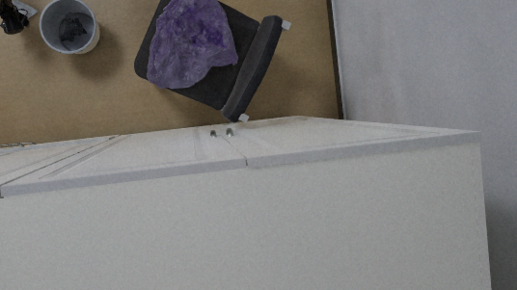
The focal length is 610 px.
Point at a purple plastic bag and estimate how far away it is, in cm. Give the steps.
Location: (182, 56)
Opposite edges: (149, 47), (224, 11)
Apparent size = sqrt((224 - 149)**2 + (47 - 11)**2) = 83 px
True size ~ 31.4 cm
Distance = focal length * true size / apparent size = 610 * 31.4 / 83 = 230.8 cm
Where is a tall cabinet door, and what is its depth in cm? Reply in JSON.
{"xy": [212, 149], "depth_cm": 124.5}
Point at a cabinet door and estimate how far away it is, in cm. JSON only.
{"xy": [294, 145], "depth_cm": 112.9}
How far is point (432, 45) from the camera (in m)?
1.70
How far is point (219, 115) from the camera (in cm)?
278.8
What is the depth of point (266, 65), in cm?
198.6
